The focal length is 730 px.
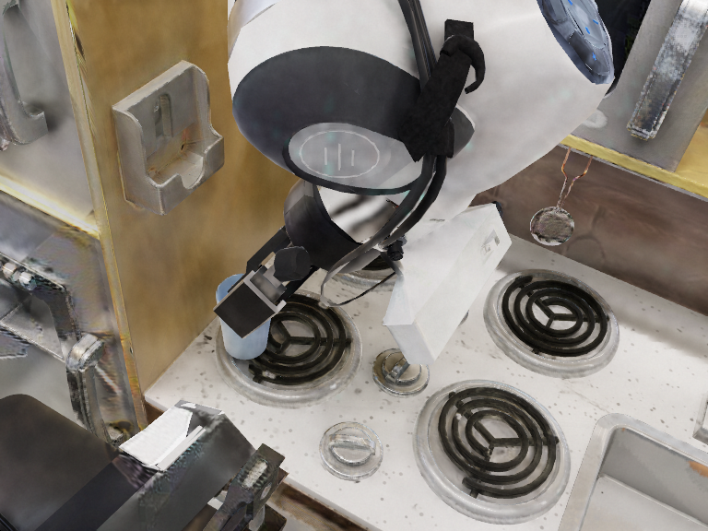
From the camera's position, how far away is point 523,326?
2.333ft

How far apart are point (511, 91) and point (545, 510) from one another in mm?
389

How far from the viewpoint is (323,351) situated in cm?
66.2

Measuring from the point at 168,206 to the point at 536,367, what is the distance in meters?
0.382

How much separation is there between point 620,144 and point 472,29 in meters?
0.261

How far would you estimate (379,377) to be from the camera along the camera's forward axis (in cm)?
66.3

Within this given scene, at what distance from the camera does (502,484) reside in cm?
59.2

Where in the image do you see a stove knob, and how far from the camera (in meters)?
(355, 449), 0.603 meters

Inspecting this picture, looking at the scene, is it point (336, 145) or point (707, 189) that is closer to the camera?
point (336, 145)

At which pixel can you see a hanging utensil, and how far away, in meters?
[556,218], 0.720 meters

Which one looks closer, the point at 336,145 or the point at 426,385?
the point at 336,145

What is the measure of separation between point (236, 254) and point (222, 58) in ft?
0.689

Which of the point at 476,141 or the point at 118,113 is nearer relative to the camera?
the point at 476,141

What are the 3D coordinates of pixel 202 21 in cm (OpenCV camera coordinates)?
(-10.1, -16.2, 48.9)

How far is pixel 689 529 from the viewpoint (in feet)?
2.188

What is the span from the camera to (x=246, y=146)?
2.021 ft

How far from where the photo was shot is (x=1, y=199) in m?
0.558

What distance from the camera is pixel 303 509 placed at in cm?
61.3

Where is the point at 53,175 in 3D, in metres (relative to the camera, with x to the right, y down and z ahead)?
(-0.201, -0.060, 0.491)
